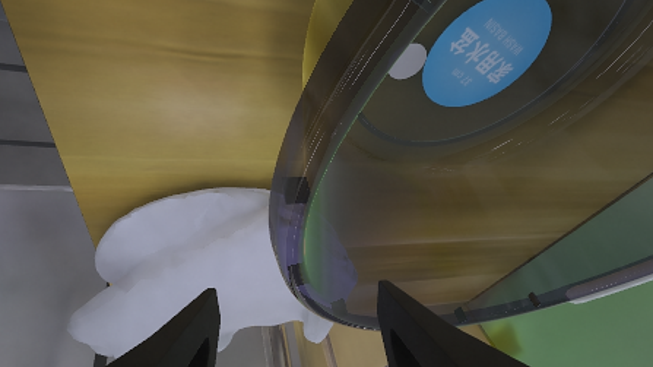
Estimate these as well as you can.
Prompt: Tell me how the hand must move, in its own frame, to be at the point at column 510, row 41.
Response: Right 17.2 cm, up 8.0 cm, forward 19.1 cm

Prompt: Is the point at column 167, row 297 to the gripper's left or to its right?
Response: Left

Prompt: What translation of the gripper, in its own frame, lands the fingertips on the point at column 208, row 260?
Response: Left 7.7 cm, down 11.2 cm, forward 17.4 cm

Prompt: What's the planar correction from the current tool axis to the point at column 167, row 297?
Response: Left 11.8 cm, down 14.9 cm

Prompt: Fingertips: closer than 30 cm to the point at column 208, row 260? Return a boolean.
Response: True

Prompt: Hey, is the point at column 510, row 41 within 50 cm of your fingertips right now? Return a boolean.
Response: True

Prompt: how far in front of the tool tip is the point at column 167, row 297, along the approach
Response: 16.8 cm

